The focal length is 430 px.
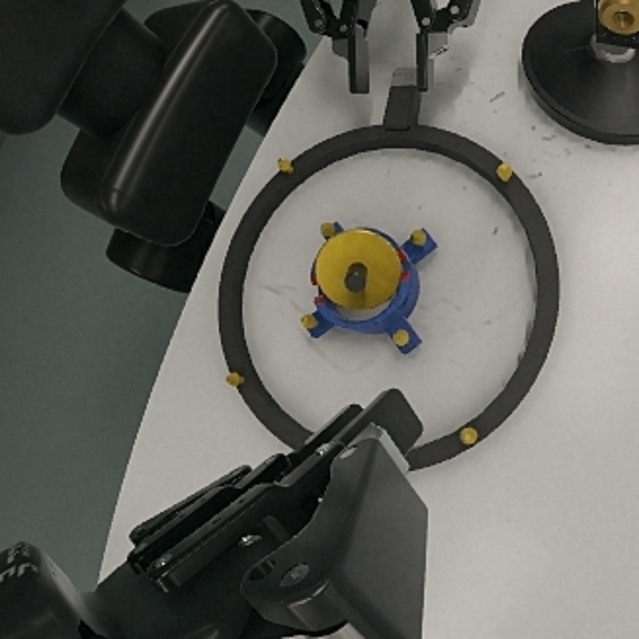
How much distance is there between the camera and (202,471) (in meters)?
0.315

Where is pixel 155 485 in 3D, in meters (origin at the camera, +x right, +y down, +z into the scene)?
(-0.142, 0.144, 0.335)

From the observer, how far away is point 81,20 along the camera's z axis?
0.808 ft

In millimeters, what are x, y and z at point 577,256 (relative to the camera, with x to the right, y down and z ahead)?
(152, -33, 221)

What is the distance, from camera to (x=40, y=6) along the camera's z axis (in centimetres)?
21.4

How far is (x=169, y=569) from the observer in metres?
0.085

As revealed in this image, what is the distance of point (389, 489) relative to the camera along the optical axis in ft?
0.307

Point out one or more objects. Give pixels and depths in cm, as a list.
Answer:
- desk stand (638, 85): 18.9 cm
- diaphragm (339, 264): 24.4 cm
- ring (514, 391): 21.6 cm
- housing (389, 321): 24.5 cm

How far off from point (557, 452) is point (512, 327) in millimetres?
80

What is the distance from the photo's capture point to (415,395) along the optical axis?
254mm

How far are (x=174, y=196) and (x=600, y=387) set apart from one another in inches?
15.45

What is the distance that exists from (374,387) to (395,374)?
0.016m

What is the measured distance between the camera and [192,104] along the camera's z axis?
14.43 inches

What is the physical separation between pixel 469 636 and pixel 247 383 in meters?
0.225

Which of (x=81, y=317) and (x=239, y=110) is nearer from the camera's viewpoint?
(x=239, y=110)

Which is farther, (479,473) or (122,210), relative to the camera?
(122,210)

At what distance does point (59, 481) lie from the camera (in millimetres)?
1554
